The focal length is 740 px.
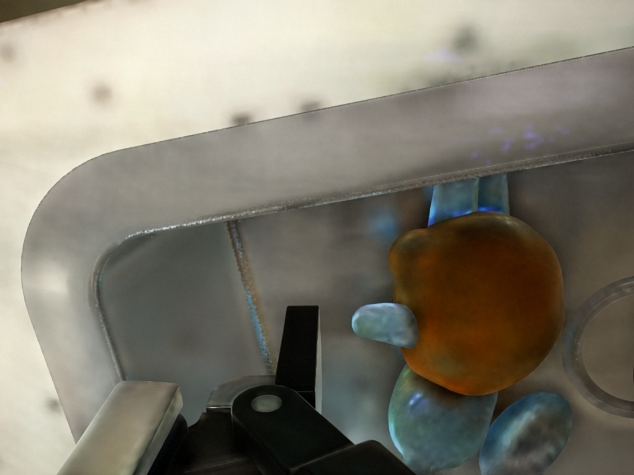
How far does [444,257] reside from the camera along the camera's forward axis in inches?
6.61

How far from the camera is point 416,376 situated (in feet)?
0.615

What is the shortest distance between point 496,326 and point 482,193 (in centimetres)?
3.8

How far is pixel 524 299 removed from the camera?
0.165 m

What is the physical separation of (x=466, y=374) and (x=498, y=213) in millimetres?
39

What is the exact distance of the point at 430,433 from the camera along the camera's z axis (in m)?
0.179

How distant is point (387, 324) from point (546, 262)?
0.127ft

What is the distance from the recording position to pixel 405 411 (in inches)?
7.19

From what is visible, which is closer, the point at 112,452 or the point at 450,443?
the point at 112,452

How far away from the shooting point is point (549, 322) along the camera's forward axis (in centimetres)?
17.0

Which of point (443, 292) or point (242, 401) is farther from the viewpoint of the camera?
point (443, 292)

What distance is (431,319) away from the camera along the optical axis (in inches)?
6.64

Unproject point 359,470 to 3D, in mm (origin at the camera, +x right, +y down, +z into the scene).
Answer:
(5, 29, 91)

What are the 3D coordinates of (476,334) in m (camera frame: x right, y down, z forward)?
(0.035, 0.022, 0.165)

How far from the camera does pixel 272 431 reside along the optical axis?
0.107 m

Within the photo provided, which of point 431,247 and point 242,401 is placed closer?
point 242,401
